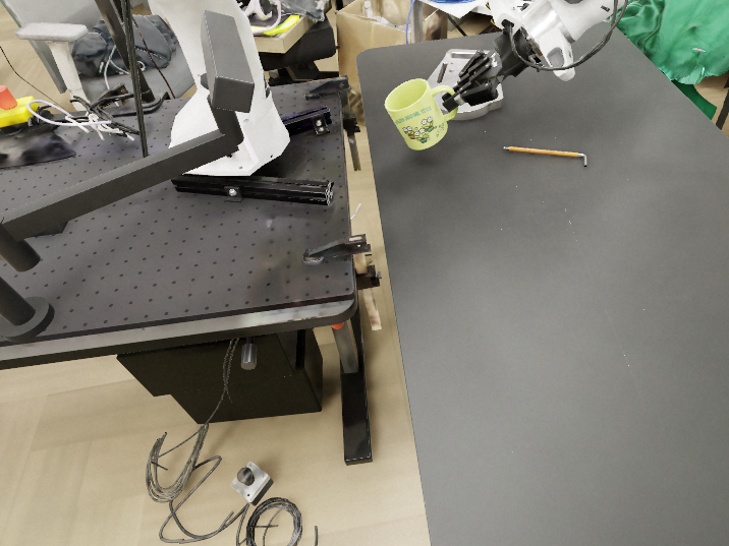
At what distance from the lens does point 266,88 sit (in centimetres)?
81.6

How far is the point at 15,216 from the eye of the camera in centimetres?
48.6

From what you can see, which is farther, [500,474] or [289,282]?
[289,282]

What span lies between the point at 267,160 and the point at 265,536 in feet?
3.141

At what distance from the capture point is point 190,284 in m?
0.771

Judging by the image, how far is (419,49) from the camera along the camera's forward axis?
4.112 feet

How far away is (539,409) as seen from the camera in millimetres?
612

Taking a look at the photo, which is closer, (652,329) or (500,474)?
(500,474)

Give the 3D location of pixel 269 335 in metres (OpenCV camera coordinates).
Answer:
(-0.207, 0.135, 1.087)

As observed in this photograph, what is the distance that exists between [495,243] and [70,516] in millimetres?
1339

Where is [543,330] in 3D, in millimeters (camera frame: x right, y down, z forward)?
(255, 82, 682)

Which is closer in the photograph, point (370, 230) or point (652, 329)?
point (652, 329)

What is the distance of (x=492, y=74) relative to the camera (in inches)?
30.72

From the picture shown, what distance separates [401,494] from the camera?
4.223ft

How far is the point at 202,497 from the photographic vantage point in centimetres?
134.7

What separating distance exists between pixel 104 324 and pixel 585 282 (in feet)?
2.370

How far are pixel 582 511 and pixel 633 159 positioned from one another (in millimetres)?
658

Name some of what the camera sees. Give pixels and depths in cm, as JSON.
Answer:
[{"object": "green mug", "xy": [413, 126], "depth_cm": 85.3}]
